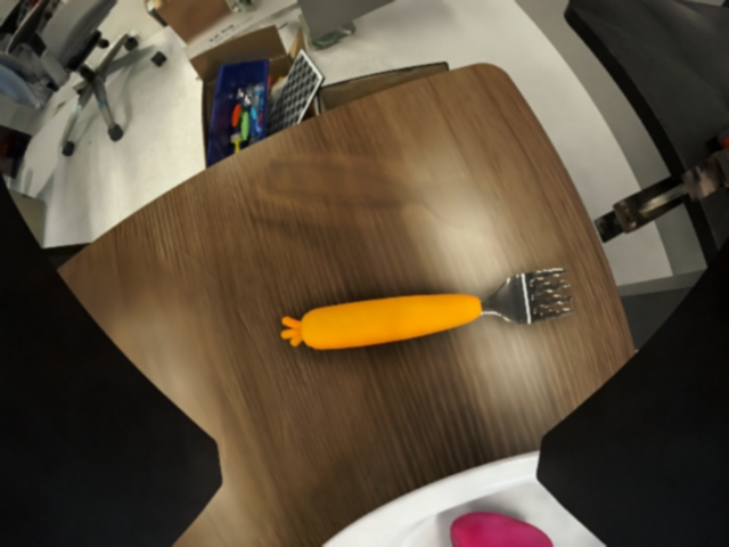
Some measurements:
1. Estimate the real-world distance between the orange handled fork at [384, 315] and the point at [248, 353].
0.084 meters
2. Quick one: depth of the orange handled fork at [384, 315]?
0.156 meters
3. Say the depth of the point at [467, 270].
0.173 meters
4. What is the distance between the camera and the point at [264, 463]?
0.173 meters
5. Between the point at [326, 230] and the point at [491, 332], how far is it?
0.105 meters
